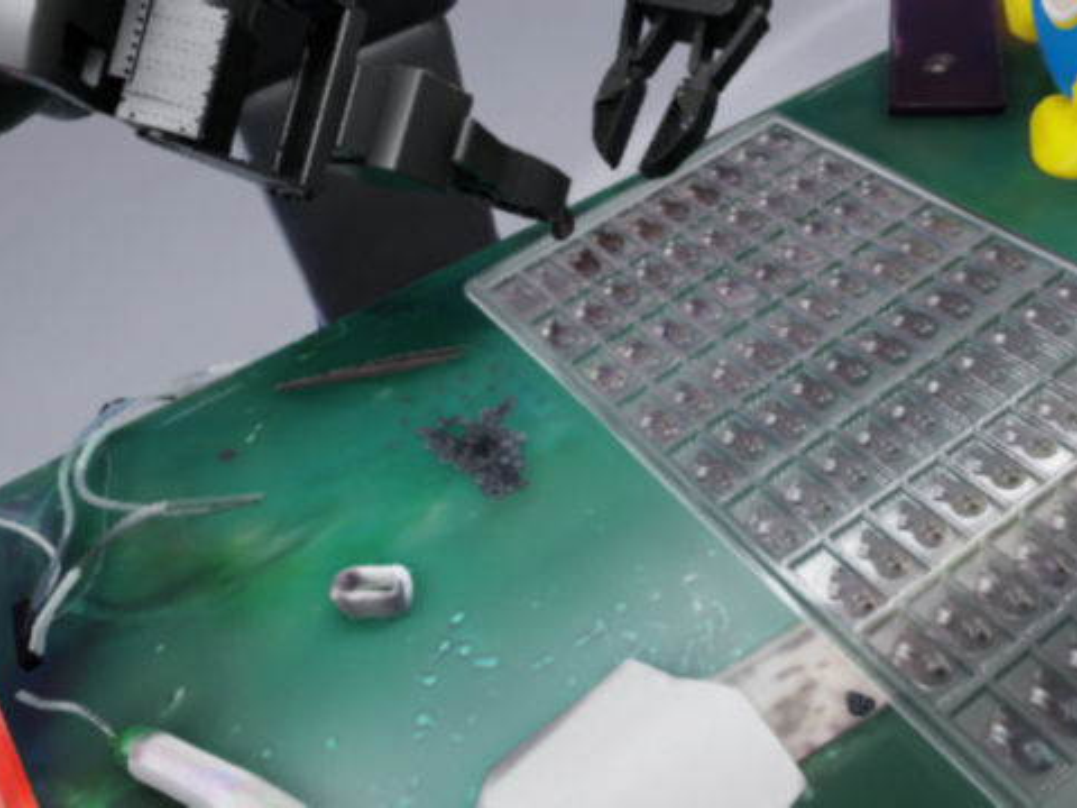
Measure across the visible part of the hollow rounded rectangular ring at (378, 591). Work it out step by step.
Physical size ≈ 4.4 cm
Edges: (329, 591), (412, 591)
Size in pixels = 412 − 329 = 83 px
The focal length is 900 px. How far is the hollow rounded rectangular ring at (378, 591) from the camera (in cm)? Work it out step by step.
Distance from the camera = focal length × physical size ÷ size in pixels = 900 × 4.4 ÷ 83 = 47.7 cm
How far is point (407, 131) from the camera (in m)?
0.461
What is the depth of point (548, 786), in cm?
40.5
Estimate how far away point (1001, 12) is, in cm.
74.0
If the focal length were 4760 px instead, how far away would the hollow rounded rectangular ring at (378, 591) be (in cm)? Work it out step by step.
Distance from the camera = focal length × physical size ÷ size in pixels = 4760 × 4.4 ÷ 83 = 252.3 cm
